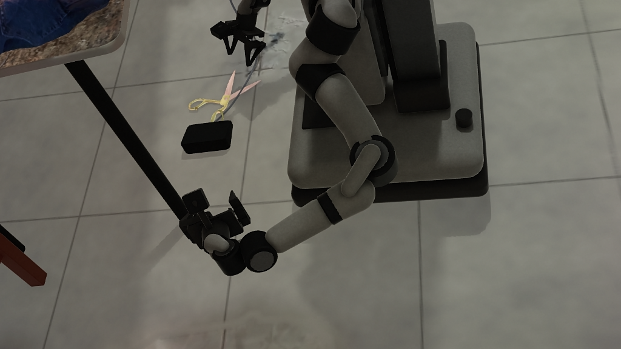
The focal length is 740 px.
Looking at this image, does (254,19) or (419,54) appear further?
(254,19)

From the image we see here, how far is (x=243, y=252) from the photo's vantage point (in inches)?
55.56

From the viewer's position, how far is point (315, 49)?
4.837 feet

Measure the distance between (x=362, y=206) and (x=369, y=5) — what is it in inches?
17.60

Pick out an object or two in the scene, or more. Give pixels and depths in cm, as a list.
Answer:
- yellow handled scissors [228, 95]: 224.9 cm

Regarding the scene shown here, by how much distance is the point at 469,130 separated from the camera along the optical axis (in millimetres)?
1738

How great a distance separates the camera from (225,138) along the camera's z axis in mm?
2109

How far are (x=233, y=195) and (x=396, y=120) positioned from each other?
1.578ft

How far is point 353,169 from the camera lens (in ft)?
4.545

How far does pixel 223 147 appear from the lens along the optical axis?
2.128m

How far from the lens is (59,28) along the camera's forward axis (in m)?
1.258

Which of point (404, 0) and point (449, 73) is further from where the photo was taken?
point (449, 73)

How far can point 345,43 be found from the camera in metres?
1.459

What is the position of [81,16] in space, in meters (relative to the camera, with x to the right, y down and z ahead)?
(-0.392, -0.271, 1.268)

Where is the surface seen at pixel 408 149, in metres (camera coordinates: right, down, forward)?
(0.231, -0.058, 1.745)

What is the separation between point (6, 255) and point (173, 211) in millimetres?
432

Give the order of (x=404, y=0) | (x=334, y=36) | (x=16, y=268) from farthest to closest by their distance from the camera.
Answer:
1. (x=16, y=268)
2. (x=404, y=0)
3. (x=334, y=36)

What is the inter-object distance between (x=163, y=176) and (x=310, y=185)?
371mm
